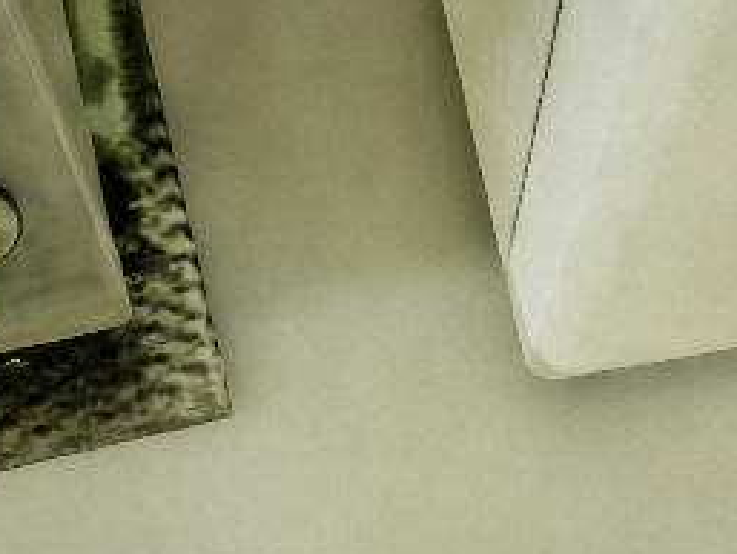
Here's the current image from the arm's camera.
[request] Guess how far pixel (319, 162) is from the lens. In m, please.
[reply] 0.364
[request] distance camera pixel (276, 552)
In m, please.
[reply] 0.327
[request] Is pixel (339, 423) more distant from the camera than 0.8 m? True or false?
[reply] false
